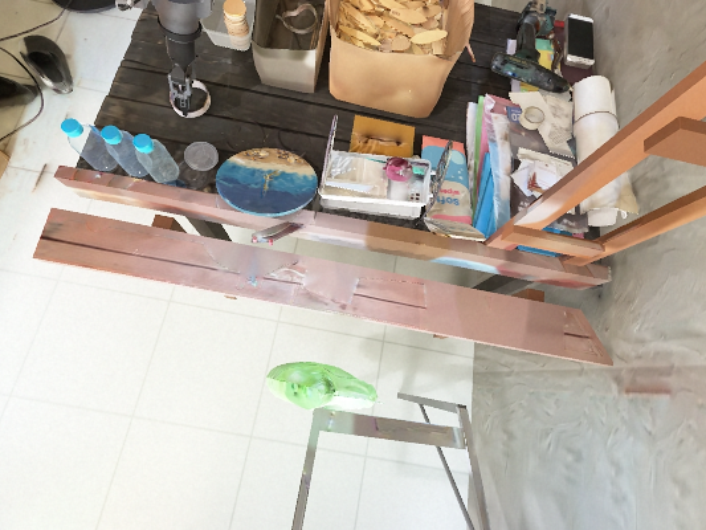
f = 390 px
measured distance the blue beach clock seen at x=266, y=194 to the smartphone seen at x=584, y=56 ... 891 mm
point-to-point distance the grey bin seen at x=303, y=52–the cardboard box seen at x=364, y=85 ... 144 mm
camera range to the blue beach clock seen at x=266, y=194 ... 766 mm
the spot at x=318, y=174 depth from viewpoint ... 866 mm
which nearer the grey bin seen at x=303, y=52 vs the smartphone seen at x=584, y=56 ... The grey bin
